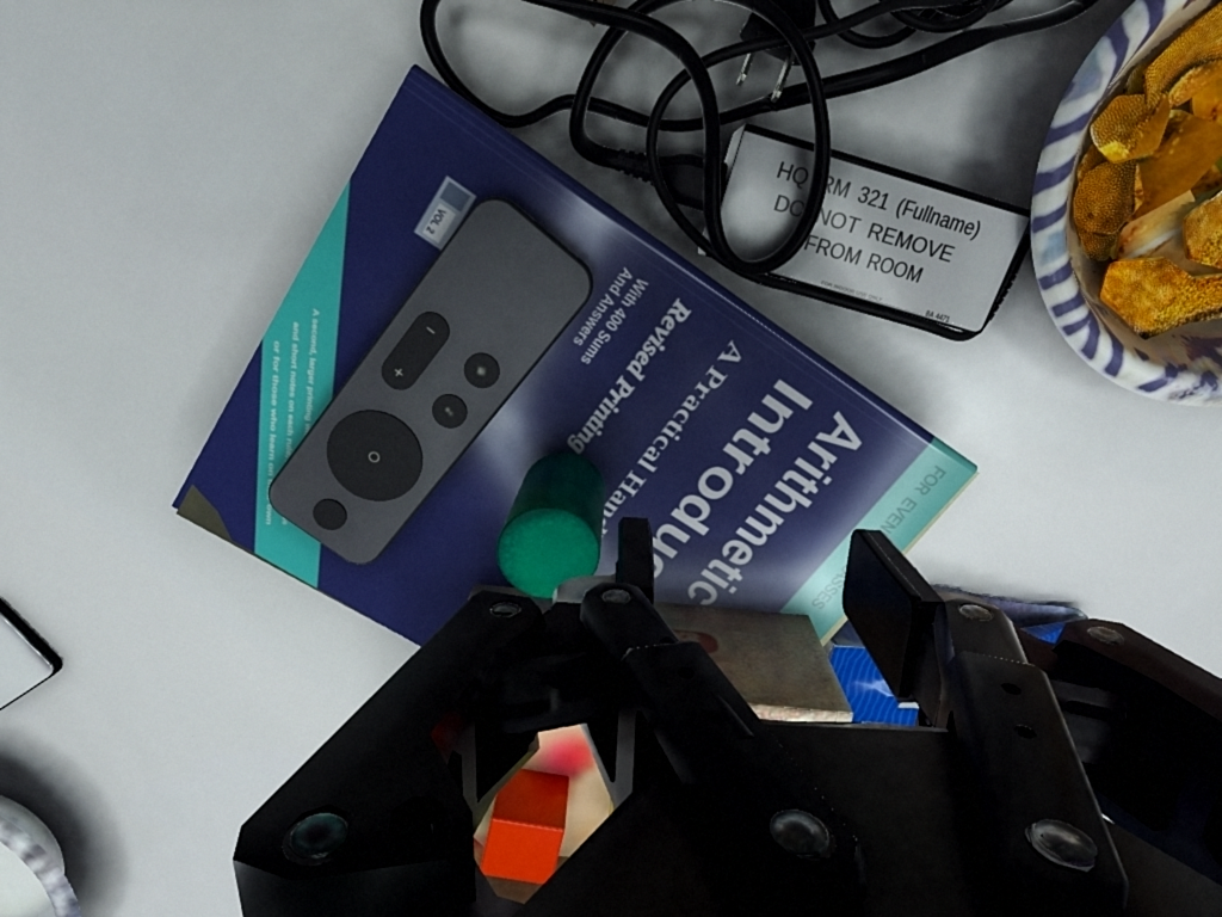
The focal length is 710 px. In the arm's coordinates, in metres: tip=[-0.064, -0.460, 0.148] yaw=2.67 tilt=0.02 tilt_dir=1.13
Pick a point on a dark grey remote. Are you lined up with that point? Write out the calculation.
Dark grey remote: at (517, 266)
Spot straight below the gripper: (702, 445)
Gap right in the image ≈ -0.066 m
Gap up in the image ≈ 0.061 m
Image right, in the arm's axes = (cos(yaw), sin(yaw)) = (cos(2.67), sin(2.67)) = (-0.891, 0.454)
Image up, in the arm's axes = (-sin(yaw), cos(yaw)) = (-0.454, -0.891)
Move = gap right · image right + gap up · image up = -0.066 · (-0.891, 0.454) + 0.061 · (-0.454, -0.891) = (0.031, -0.084) m
Target = tip + move = (-0.064, -0.460) + (0.031, -0.084) = (-0.033, -0.544) m
Distance to move = √(0.031² + (-0.084)²) = 0.090 m
Lined up (within 0.02 m)? 0.090 ≥ 0.02, so no
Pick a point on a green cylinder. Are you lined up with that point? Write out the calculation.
Green cylinder: at (562, 549)
Spot straight below the gripper: (702, 445)
Gap right in the image ≈ -0.046 m
Gap up in the image ≈ -0.017 m
Image right, in the arm's axes = (cos(yaw), sin(yaw)) = (cos(2.67), sin(2.67)) = (-0.891, 0.454)
Image up, in the arm's axes = (-sin(yaw), cos(yaw)) = (-0.454, -0.891)
Move = gap right · image right + gap up · image up = -0.046 · (-0.891, 0.454) + (-0.017) · (-0.454, -0.891) = (0.049, -0.006) m
Target = tip + move = (-0.064, -0.460) + (0.049, -0.006) = (-0.015, -0.466) m
Distance to move = √(0.049² + (-0.006)²) = 0.049 m
Lined up (within 0.02 m)? 0.049 ≥ 0.02, so no
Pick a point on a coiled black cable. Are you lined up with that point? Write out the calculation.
Coiled black cable: at (962, 12)
Spot straight below the gripper: (702, 445)
Gap right in the image ≈ 0.083 m
Gap up in the image ≈ 0.148 m
Image right, in the arm's axes = (cos(yaw), sin(yaw)) = (cos(2.67), sin(2.67)) = (-0.891, 0.454)
Image up, in the arm's axes = (-sin(yaw), cos(yaw)) = (-0.454, -0.891)
Move = gap right · image right + gap up · image up = 0.083 · (-0.891, 0.454) + 0.148 · (-0.454, -0.891) = (-0.141, -0.094) m
Target = tip + move = (-0.064, -0.460) + (-0.141, -0.094) = (-0.205, -0.554) m
Distance to move = √((-0.141)² + (-0.094)²) = 0.169 m
Lined up (within 0.02 m)? 0.169 ≥ 0.02, so no
